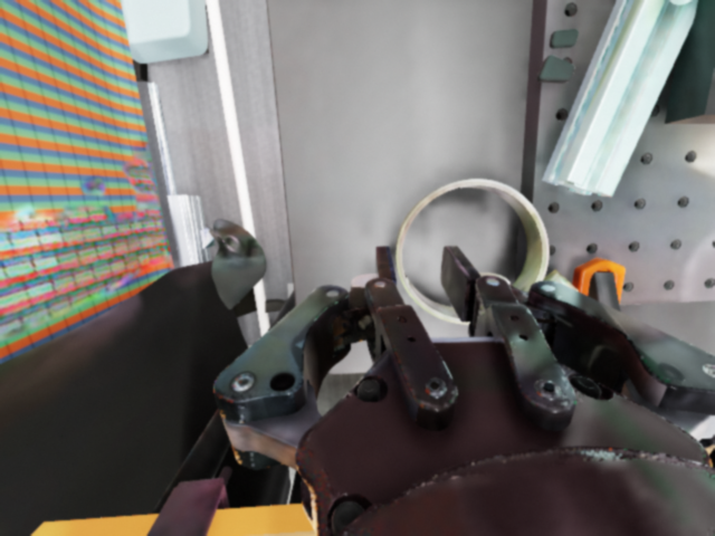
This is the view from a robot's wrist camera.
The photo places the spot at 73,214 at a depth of 62.1 cm.
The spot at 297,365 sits 8.7 cm from the camera.
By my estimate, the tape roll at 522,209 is 18.0 cm from the camera.
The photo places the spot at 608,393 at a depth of 8.4 cm.
